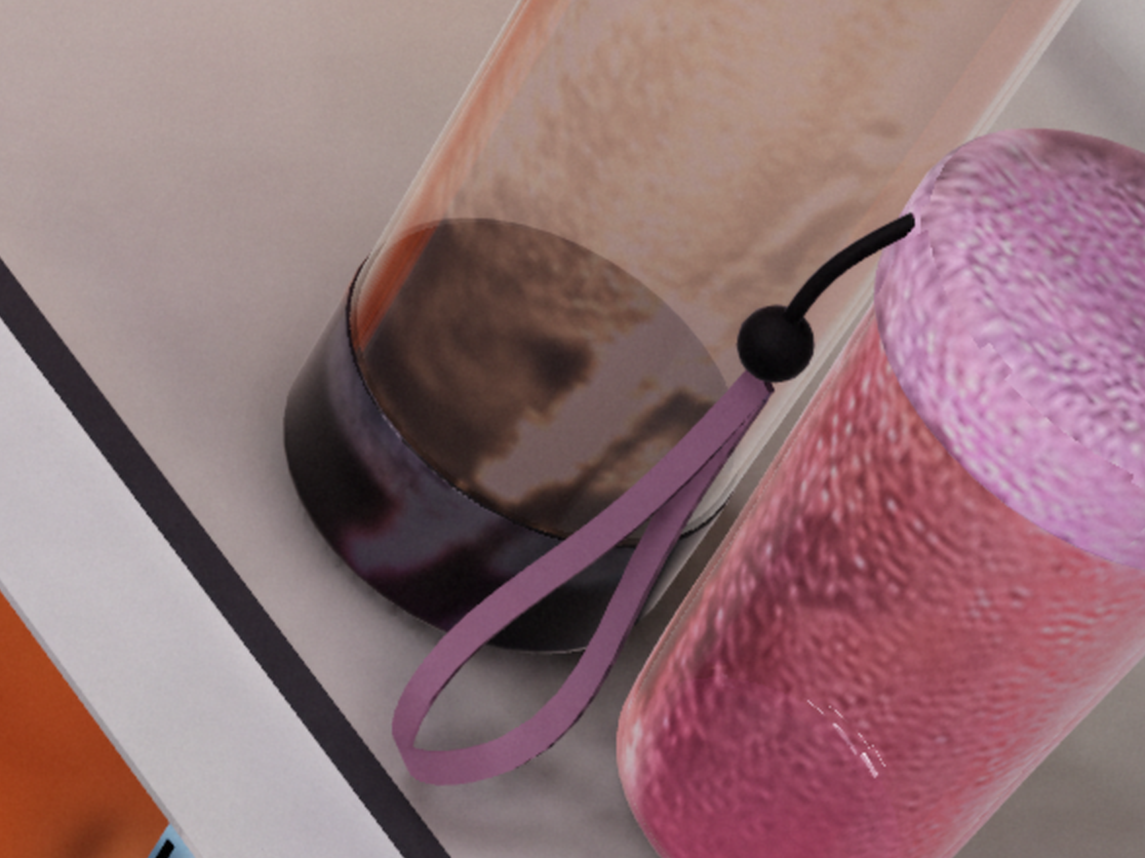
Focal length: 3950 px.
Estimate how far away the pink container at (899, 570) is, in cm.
63.5
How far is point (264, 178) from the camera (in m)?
0.718
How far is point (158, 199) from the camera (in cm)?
70.0
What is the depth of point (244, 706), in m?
0.646
